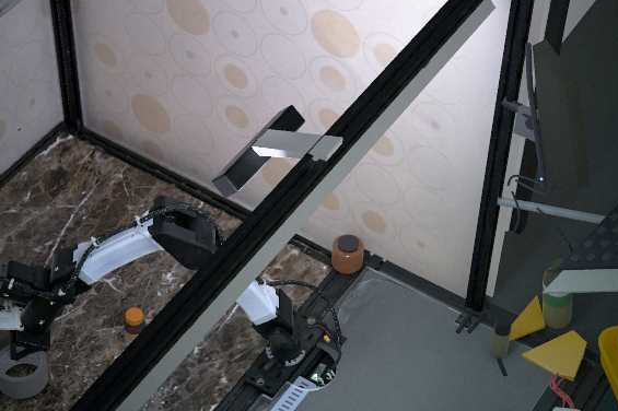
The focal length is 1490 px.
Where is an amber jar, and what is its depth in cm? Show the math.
Location: (352, 265)
Endpoints: (332, 254), (362, 254)
Span in the image = 362 − 332 = 30 px
Actual span ≈ 6.1 cm
Distance from the camera = focal length × actual span ÷ span in the image = 1490 × 6.1 ÷ 30 = 303.0 cm
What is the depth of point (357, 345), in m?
2.915
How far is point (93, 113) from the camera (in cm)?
332.7
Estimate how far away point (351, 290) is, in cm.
301.1
